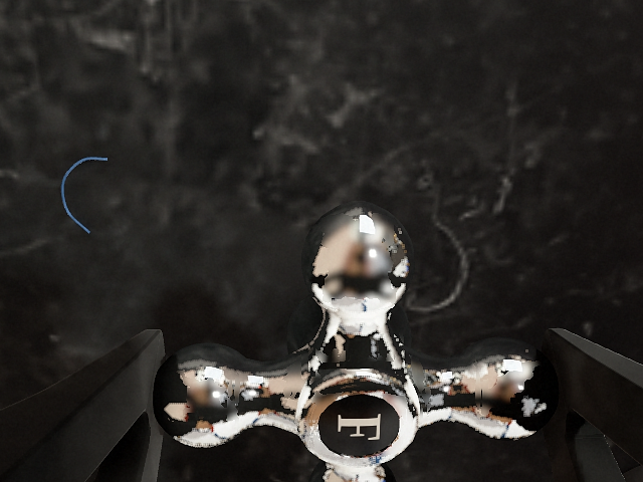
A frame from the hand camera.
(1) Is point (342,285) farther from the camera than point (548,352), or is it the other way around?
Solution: point (548,352)
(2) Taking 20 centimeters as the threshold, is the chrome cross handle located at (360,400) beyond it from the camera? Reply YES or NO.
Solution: NO
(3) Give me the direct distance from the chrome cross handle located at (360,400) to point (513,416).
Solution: about 2.4 centimeters
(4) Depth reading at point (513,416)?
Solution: about 11.0 centimeters
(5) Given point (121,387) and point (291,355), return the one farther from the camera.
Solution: point (291,355)
